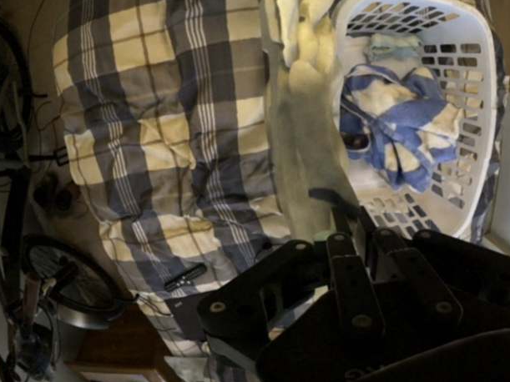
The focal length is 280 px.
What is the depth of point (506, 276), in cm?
7.8
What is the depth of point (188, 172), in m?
0.678
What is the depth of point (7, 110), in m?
1.020
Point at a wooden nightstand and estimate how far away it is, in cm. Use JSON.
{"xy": [104, 353], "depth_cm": 112.4}
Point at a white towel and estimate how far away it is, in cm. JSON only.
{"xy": [295, 28], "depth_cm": 16.6}
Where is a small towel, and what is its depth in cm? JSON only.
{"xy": [387, 49], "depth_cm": 62.4}
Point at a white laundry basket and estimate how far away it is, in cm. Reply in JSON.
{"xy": [431, 202], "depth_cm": 73.4}
